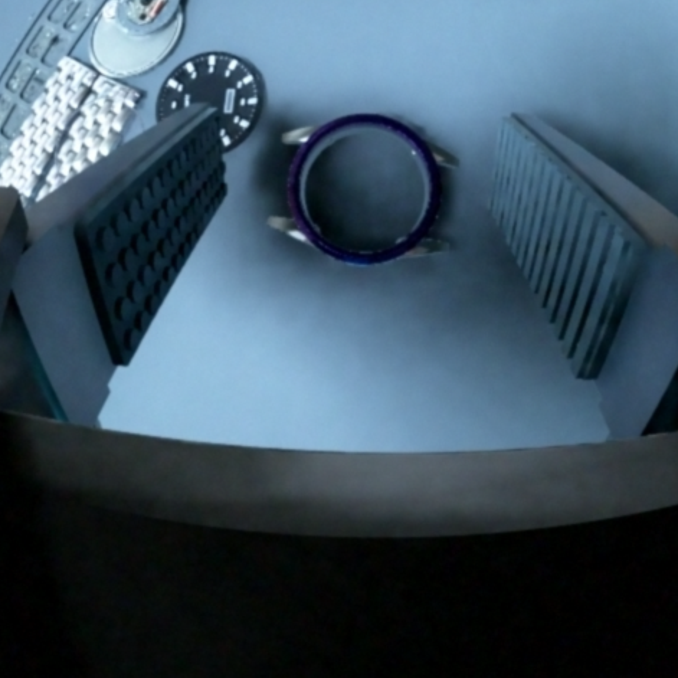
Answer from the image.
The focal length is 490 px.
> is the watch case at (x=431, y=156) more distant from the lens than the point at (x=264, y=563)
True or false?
True
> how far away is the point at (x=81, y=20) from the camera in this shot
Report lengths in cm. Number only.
12.0
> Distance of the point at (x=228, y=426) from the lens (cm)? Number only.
13.6
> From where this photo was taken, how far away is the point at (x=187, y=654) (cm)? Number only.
1.7
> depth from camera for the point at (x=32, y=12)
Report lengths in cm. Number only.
11.9
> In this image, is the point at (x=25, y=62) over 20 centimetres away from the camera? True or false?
False
